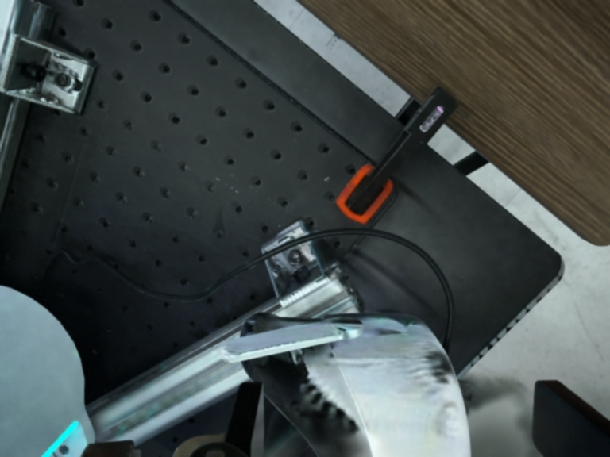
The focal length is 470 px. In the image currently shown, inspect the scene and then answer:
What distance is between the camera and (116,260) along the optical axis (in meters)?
0.382

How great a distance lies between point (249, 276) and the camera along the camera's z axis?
0.376 m

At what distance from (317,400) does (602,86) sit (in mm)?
298

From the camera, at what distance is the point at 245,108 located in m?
0.346

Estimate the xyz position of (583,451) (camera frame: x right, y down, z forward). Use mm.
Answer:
(72, 58, 124)

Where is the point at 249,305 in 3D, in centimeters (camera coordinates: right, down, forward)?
(-4.5, 6.2, 38.2)

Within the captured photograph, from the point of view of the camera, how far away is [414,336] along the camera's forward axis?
0.853 feet

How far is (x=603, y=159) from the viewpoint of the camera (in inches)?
13.83

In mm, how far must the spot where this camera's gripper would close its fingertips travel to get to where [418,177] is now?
226

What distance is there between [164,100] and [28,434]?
0.244 meters

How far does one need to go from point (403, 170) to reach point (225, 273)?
16.0 centimetres

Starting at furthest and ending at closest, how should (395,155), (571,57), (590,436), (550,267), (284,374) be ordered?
1. (550,267)
2. (571,57)
3. (395,155)
4. (284,374)
5. (590,436)

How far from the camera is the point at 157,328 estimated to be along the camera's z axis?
39.3 centimetres

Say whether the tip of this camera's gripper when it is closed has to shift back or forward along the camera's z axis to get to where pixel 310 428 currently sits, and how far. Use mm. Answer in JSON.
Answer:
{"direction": "forward", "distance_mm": 72}

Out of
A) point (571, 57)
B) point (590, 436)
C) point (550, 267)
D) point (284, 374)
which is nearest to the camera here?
point (590, 436)

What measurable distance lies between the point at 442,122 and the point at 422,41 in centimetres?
7.6

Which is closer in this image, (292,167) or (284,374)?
(284,374)

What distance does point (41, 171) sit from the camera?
1.215 ft

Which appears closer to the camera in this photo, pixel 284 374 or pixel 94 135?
pixel 284 374

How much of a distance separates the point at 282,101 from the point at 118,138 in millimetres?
128

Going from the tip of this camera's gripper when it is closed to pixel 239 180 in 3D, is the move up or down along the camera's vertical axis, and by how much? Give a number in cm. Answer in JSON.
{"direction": "up", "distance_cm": 9.2}

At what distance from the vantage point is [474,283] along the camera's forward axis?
14.75 inches

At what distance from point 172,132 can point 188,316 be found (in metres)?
0.147

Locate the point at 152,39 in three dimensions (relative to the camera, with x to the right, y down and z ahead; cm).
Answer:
(-10.9, -13.6, 34.0)

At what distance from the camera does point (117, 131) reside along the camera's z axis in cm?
35.8

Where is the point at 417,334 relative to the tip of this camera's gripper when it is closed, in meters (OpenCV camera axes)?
(0.034, 0.003, 0.100)
